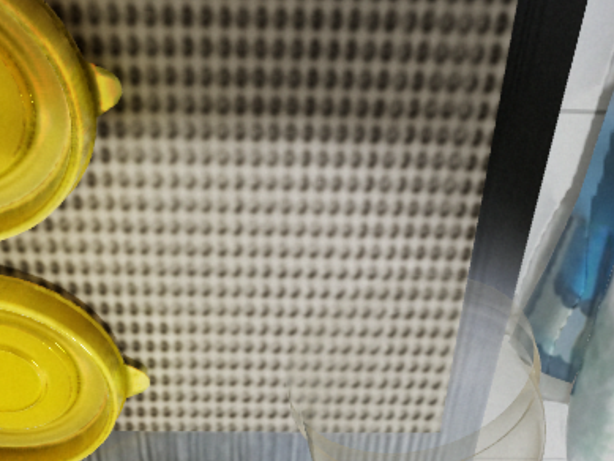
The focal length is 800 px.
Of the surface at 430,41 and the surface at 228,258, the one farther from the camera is the surface at 228,258.
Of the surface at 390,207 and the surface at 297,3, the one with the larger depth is the surface at 390,207.
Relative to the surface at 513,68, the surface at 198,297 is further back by 3.3 centimeters.
